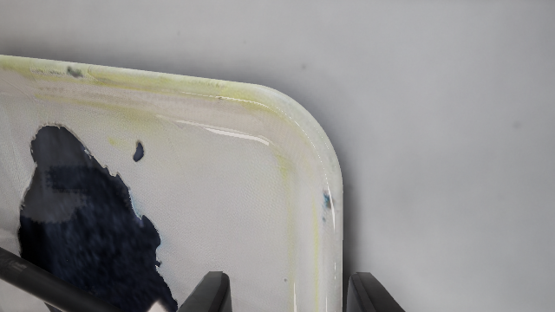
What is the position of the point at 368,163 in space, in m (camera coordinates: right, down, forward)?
(0.025, 0.002, 0.127)

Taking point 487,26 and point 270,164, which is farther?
point 270,164

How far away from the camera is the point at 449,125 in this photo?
0.11m

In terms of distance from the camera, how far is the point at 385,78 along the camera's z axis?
0.12 metres

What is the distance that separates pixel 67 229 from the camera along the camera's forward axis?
218 mm

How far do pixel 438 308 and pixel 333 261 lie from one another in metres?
0.03

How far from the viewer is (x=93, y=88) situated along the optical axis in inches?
6.51

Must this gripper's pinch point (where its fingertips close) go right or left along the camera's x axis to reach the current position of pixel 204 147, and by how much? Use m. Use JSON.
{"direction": "left", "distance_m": 0.028}

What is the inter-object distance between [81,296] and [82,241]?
25mm

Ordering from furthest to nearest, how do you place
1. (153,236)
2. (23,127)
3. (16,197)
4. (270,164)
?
(16,197)
(23,127)
(153,236)
(270,164)

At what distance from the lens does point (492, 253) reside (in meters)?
0.12

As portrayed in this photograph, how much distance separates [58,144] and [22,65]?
0.04 m

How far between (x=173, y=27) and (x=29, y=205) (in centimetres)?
13.9

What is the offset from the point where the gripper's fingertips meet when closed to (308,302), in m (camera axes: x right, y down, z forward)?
(0.007, 0.009, 0.030)

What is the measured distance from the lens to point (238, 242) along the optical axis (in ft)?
0.53

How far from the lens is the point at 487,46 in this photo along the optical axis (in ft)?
0.33

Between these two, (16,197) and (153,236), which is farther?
(16,197)

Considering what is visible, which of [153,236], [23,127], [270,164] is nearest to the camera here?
[270,164]

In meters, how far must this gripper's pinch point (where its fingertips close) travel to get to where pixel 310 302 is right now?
0.03

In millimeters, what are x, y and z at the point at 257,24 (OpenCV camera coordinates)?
(-6, -37, 131)

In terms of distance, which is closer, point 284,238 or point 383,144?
point 383,144

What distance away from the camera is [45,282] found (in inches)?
8.35

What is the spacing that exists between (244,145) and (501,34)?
78 mm

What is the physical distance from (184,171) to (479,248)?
0.10m

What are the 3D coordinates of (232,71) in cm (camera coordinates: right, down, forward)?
(-1.4, -2.6, 14.1)

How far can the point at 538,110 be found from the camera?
0.330ft

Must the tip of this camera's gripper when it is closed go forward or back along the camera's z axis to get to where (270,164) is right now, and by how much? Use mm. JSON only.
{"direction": "forward", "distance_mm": 25}
